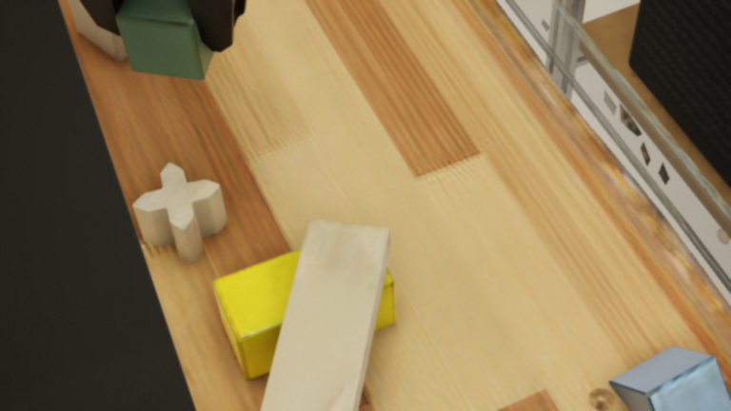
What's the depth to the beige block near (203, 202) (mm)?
466 mm
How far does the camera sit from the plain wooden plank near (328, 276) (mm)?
417 mm
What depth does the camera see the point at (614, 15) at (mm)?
1061 mm
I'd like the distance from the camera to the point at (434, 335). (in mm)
452 mm
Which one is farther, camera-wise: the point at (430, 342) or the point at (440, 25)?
the point at (440, 25)
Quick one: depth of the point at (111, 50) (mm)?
539 mm
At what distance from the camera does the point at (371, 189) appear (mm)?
494 mm
